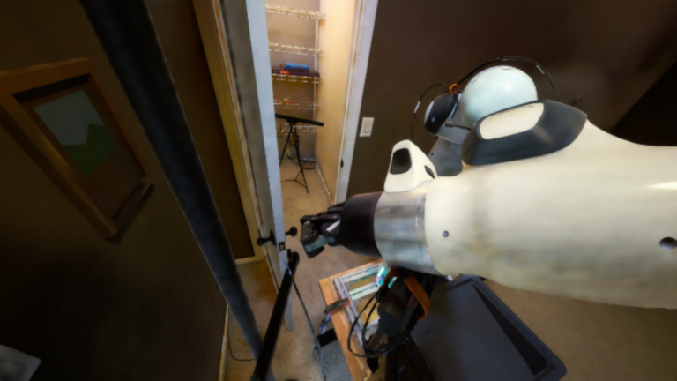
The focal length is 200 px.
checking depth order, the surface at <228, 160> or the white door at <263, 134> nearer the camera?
white door at <263, 134>
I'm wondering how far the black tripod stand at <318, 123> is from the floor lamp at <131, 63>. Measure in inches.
82.0
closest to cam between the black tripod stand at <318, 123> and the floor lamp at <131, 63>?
floor lamp
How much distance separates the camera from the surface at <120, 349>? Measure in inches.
19.2
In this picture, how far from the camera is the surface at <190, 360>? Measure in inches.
32.1
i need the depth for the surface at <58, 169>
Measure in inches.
14.5
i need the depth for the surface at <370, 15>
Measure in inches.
36.3
